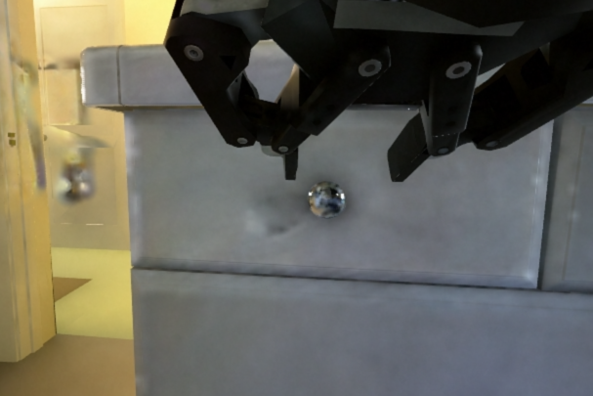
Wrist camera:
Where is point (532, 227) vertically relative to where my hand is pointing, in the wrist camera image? down: 24 millimeters
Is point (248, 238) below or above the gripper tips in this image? below
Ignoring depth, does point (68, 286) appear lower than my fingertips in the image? yes
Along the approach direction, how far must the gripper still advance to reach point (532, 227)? 65 millimeters
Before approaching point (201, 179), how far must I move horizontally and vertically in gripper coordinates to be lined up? left: 114 millimeters, up: 22 millimeters
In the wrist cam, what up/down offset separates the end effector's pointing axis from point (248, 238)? down: 27 millimeters
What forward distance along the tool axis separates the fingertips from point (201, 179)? 66 millimeters
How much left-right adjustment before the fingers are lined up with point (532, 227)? right: 170 millimeters
